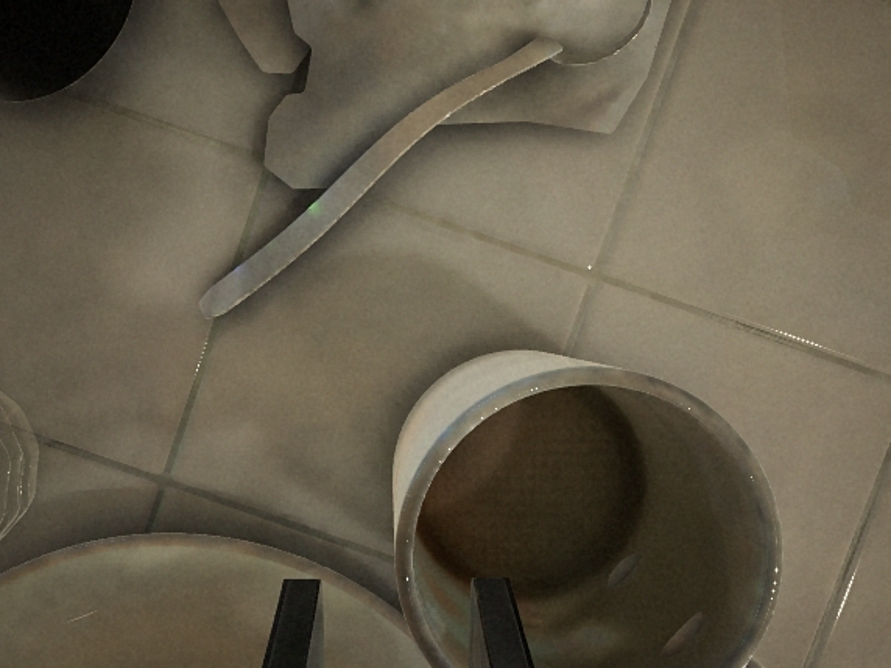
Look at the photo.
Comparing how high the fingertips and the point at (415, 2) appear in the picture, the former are lower.
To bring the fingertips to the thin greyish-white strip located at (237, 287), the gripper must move 5 cm left, 4 cm up and 12 cm forward.
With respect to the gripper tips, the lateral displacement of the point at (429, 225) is 1 cm right.
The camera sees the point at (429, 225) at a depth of 28 cm.
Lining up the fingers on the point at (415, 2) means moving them 1 cm right and 13 cm up.
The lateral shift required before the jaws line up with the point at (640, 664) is 6 cm right.
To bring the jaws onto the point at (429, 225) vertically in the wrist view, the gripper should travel 6 cm up.
